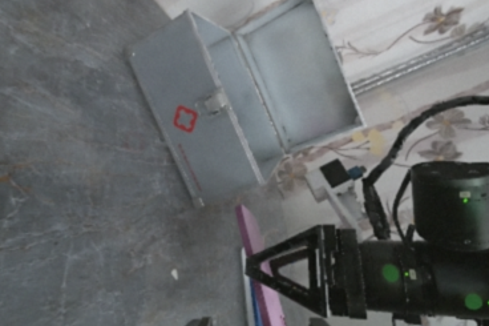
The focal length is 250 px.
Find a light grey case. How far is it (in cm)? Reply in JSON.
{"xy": [214, 157], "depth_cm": 35.2}
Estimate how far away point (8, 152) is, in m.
0.20
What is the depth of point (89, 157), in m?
0.26
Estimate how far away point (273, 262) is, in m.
0.30
